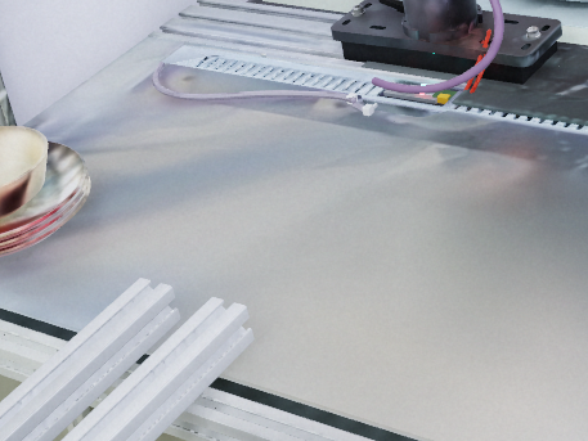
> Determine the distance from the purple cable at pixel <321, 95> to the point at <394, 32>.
~9 centimeters
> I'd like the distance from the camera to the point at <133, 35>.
~145 centimeters
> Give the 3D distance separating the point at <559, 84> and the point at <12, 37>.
~48 centimeters
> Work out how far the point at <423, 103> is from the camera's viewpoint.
~126 centimeters
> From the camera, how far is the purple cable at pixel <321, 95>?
~129 centimeters
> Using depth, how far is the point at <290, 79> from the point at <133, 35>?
~20 centimeters
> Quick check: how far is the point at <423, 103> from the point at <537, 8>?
~18 centimeters
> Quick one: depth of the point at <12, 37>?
~132 centimeters
